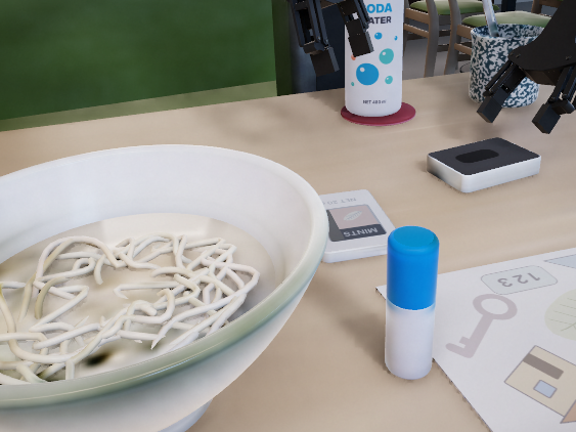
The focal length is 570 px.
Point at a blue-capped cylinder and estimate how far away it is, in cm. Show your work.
Location: (399, 359)
Endpoints: (385, 336), (433, 339)
Apparent size = √((433 − 385)² + (339 − 336)²) = 48 px
Real size ≈ 2.5 cm
Depth = focal length × real size / apparent size = 570 × 2.5 / 48 = 29.7 cm
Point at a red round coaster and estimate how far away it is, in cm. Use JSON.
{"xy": [388, 120], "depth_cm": 66.2}
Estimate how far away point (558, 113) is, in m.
0.495
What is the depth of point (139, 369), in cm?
17.9
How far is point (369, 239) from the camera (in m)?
0.414
